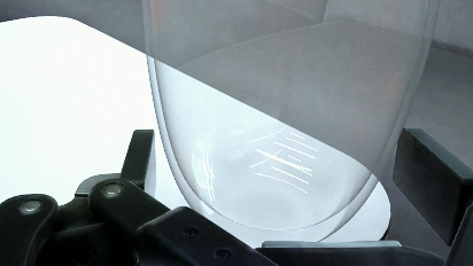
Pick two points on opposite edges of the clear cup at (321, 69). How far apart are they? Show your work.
Real span ~ 7.4 cm
Edges: (148, 69), (423, 69)
Span in the image = 423 - 148 = 275 px
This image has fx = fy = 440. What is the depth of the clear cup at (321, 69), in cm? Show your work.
Distance from the camera = focal length * real span / span in the image = 440 * 7.4 / 275 = 11.8 cm
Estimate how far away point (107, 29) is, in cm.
102.5
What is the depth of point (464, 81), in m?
0.72
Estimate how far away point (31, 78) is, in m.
0.29
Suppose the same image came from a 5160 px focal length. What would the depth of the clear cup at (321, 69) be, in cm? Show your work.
Distance from the camera = focal length * real span / span in the image = 5160 * 7.4 / 275 = 138.9 cm
